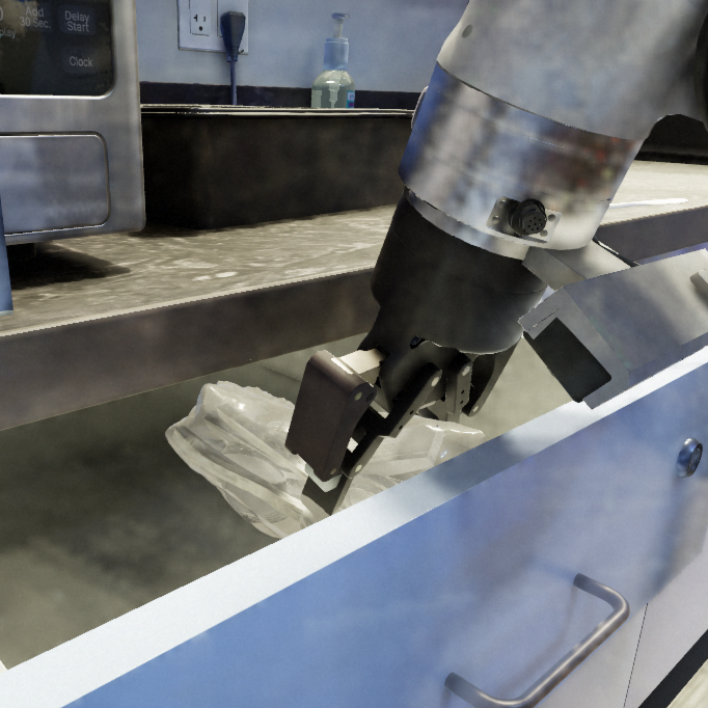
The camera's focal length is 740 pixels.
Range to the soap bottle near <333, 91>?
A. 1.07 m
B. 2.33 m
A.
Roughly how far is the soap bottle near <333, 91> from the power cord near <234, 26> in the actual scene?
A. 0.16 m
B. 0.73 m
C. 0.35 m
A.
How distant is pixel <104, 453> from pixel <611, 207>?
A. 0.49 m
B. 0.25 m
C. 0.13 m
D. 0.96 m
A.
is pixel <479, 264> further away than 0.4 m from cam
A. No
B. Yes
A.
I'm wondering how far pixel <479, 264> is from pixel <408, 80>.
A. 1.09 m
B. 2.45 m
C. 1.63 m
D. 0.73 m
A.
